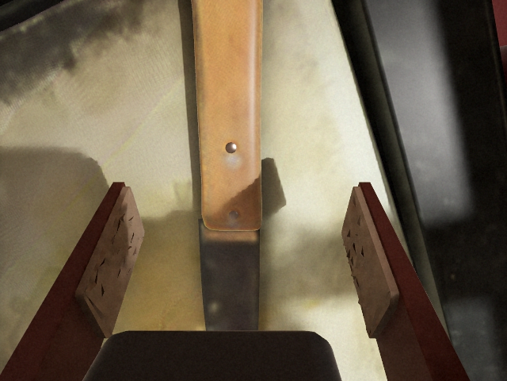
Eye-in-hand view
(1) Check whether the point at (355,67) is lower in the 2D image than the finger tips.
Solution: Nope.
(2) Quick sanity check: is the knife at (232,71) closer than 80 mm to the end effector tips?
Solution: yep
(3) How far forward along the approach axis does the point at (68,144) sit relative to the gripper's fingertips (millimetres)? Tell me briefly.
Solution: That'd be 42 mm.
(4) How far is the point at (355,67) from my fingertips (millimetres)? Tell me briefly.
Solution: About 83 mm straight-line.
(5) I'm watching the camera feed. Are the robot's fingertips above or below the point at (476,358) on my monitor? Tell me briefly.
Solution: The robot's fingertips appear above the point at (476,358) in the picture.
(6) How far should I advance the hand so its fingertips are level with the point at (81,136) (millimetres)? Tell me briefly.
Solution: Roughly 44 mm.
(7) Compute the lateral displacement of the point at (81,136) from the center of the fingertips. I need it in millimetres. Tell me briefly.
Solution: 71 mm left, roughly.
